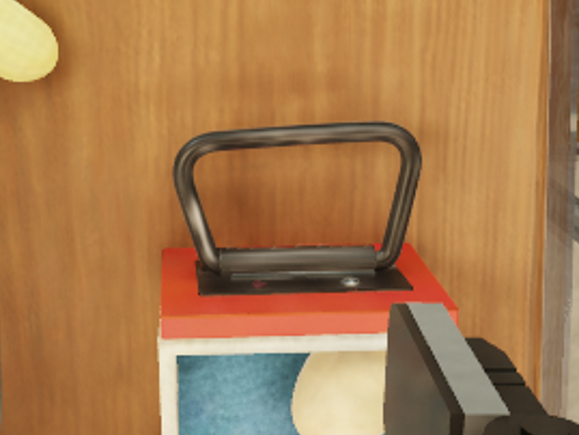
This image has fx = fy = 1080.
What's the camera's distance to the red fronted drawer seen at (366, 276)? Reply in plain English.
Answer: The depth of the red fronted drawer seen at (366, 276) is 440 millimetres.
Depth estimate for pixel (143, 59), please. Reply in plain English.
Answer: The distance between the camera and pixel (143, 59) comes out to 459 millimetres.
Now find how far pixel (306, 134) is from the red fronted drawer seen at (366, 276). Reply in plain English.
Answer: The real-world distance between the red fronted drawer seen at (366, 276) and pixel (306, 134) is approximately 62 millimetres.
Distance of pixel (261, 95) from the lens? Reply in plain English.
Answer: In this image, the depth of pixel (261, 95) is roughly 468 millimetres.
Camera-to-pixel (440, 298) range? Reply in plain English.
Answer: Measured from the camera, pixel (440, 298) is 422 millimetres away.
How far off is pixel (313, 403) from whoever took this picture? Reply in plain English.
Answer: The z-distance from the camera to pixel (313, 403) is 429 millimetres.
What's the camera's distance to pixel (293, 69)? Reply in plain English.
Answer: Pixel (293, 69) is at a depth of 466 millimetres.
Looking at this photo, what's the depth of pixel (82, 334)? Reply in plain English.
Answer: Pixel (82, 334) lies at roughly 490 millimetres from the camera.
